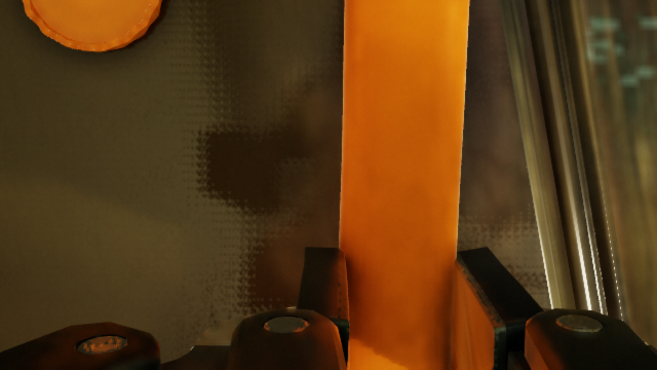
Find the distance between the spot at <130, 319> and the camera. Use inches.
6.6 inches.
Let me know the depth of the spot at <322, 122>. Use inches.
6.3 inches.
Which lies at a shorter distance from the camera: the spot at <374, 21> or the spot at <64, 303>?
The spot at <374, 21>.
